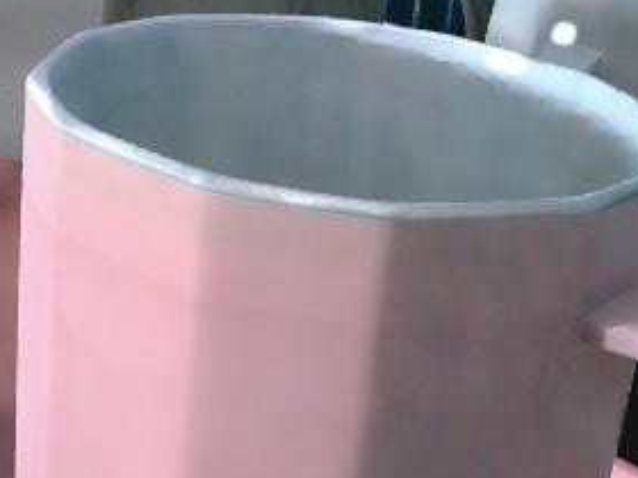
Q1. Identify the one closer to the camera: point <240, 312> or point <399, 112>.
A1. point <240, 312>

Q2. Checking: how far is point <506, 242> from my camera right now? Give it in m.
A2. 0.18

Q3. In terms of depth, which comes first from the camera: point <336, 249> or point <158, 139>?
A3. point <336, 249>

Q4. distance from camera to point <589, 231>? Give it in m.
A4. 0.18

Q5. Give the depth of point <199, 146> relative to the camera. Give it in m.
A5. 0.25

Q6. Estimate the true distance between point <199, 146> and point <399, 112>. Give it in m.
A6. 0.03

